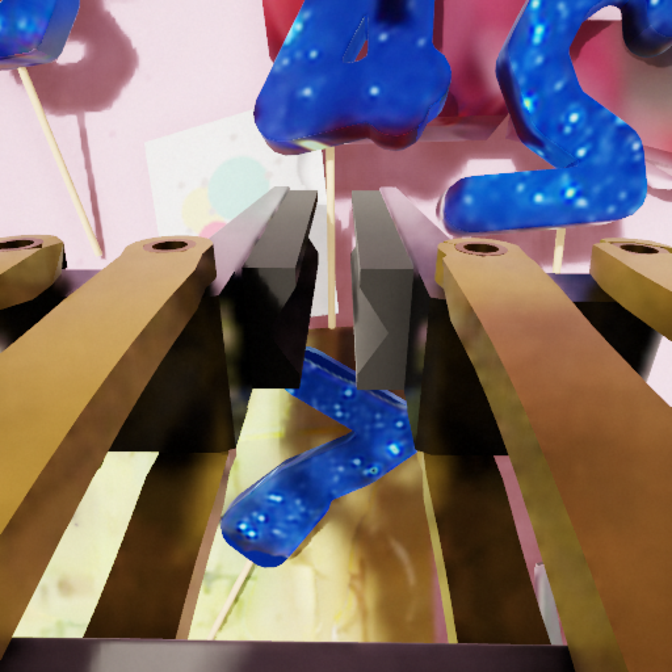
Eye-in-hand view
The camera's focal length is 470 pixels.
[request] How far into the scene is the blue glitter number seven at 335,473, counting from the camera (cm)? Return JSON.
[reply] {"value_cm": 13.2}
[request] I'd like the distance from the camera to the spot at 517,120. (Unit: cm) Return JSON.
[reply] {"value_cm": 11.1}
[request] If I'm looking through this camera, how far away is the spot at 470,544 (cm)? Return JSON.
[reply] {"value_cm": 5.1}
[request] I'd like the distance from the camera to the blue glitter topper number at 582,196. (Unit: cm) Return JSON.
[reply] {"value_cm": 10.6}
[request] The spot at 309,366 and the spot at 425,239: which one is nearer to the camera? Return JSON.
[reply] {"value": "spot at 425,239"}
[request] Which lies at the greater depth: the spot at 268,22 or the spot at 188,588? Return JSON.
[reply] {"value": "spot at 268,22"}
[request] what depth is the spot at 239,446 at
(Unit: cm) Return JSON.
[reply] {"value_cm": 14.1}
